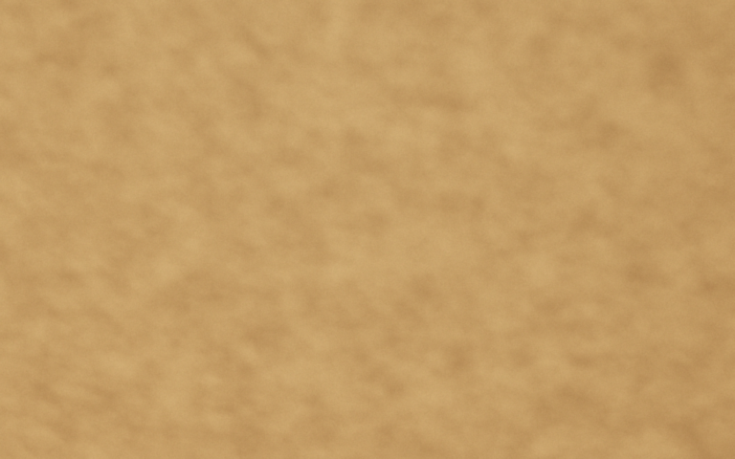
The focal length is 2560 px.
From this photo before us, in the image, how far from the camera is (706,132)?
0.34 m

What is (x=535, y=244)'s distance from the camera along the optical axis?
1.181 feet

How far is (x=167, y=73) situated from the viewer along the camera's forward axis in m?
0.35

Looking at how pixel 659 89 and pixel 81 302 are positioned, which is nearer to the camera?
pixel 659 89

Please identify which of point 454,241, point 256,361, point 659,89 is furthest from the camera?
point 256,361

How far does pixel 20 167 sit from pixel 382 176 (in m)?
0.05

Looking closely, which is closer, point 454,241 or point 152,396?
point 454,241

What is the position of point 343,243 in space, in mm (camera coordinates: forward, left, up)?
(366, 3, -2)

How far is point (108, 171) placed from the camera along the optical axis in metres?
0.36

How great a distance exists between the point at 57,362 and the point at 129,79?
60mm

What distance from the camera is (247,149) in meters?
0.36

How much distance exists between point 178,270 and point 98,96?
1.29 inches

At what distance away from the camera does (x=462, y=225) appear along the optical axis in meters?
0.36

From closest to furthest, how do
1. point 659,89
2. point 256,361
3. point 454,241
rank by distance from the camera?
1. point 659,89
2. point 454,241
3. point 256,361

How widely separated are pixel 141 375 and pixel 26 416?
0.076 feet

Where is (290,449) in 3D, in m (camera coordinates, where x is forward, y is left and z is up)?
(0.397, 0.012, -0.034)

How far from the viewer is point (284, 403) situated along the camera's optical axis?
39.0 centimetres

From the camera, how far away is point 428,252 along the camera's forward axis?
0.36m

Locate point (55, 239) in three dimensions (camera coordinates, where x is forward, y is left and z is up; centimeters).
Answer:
(37.6, 4.6, -0.1)

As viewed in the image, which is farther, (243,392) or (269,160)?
(243,392)

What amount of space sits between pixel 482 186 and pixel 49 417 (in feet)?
0.29

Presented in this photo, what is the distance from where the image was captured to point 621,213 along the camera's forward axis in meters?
0.35
